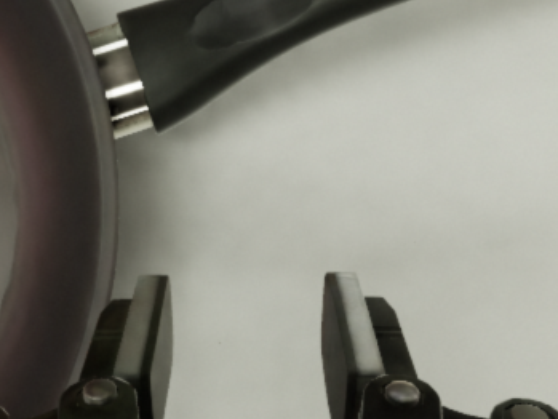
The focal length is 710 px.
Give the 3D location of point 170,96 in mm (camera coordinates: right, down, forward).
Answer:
(-36, -38, 238)

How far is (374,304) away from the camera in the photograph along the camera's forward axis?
0.146 m

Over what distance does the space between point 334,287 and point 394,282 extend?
0.503 feet

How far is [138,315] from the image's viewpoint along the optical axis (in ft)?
0.443

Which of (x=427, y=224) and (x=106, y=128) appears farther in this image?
(x=427, y=224)

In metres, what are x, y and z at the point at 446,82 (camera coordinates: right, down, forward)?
(0.071, -0.054, 0.306)

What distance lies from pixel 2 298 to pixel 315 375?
0.416 ft

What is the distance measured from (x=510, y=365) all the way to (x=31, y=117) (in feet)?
0.709

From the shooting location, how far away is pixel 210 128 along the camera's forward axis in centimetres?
29.2

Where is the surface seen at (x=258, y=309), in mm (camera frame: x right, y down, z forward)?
(-8, 40, 286)

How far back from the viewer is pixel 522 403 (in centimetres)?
11.2

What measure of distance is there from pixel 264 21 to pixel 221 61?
0.019 metres

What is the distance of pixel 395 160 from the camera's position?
299mm

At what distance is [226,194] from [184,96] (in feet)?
0.203

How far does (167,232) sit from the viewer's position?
0.286 m

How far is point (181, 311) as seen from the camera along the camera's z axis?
0.283 metres

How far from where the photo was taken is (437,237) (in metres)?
0.298

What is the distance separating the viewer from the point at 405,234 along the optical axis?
296 millimetres

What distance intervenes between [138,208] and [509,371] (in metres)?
0.165
